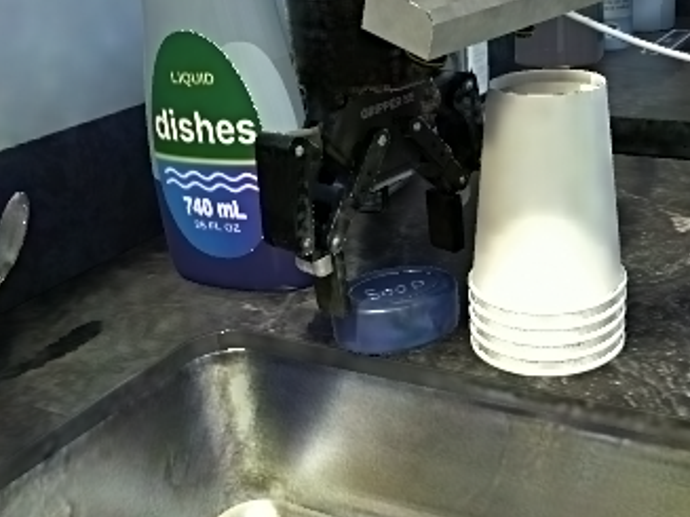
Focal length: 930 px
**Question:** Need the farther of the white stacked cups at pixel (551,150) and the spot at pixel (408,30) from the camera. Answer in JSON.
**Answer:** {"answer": "white stacked cups at pixel (551,150)"}

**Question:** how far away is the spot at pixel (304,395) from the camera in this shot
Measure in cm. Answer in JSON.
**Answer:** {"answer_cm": 56.6}

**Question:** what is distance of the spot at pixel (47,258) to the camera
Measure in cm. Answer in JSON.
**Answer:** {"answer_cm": 64.3}

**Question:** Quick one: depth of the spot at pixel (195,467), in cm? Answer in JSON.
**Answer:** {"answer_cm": 57.9}

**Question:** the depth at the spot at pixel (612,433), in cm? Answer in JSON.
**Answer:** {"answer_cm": 46.0}

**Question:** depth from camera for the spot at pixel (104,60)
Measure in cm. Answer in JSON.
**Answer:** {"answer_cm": 68.8}

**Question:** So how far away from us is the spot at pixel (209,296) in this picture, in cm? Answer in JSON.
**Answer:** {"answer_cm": 61.4}

